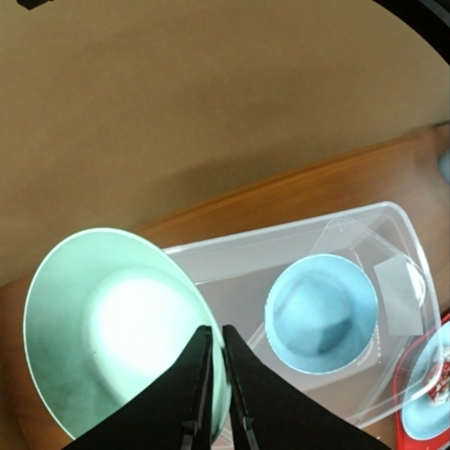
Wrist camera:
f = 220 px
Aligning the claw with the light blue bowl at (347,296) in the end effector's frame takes 6 inches to the right and 3 inches down.
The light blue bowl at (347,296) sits 9 inches from the camera.
